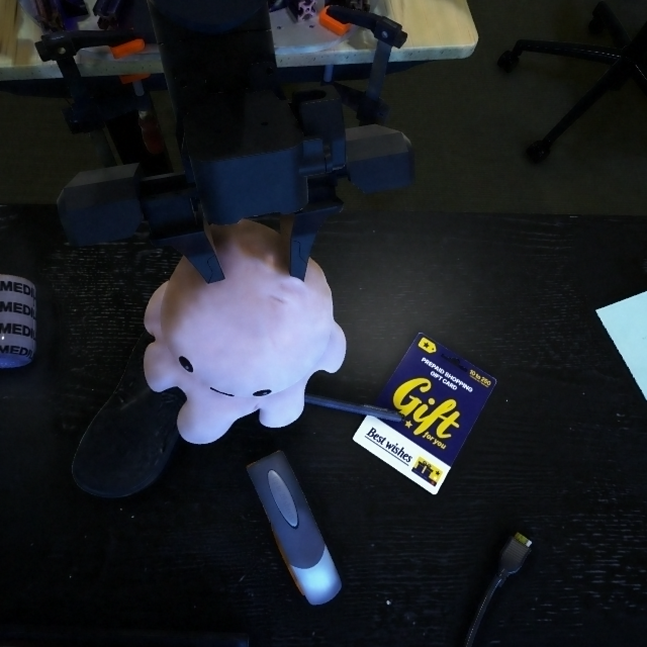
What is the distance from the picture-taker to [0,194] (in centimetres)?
137.3

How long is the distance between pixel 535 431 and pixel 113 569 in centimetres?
40.8

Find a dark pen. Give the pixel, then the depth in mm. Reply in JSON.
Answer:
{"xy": [315, 398], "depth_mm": 489}

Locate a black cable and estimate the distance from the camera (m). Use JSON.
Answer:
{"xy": [511, 555], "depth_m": 0.450}

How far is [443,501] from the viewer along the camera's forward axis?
473 mm

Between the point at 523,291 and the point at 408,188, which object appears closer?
the point at 523,291

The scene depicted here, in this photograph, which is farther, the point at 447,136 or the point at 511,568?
the point at 447,136

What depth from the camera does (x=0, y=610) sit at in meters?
0.417

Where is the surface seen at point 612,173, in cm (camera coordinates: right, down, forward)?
(88.0, -45.8, 155.3)

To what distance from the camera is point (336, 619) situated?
1.420ft

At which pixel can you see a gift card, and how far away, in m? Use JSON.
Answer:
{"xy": [437, 433], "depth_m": 0.494}

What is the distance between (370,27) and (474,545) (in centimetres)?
58.1

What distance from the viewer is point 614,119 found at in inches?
64.25

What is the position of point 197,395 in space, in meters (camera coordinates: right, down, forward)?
(-0.088, 0.050, 0.354)

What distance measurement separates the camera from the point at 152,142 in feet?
2.403

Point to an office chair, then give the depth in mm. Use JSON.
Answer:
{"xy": [627, 66], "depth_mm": 1505}

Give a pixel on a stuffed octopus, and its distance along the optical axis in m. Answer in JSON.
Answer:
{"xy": [241, 346], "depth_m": 0.301}

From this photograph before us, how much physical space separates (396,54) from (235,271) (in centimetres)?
48.9

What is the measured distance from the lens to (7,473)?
45.5 centimetres

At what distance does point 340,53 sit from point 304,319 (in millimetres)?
465

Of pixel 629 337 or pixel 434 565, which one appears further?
pixel 629 337

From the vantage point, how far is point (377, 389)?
50.7 cm
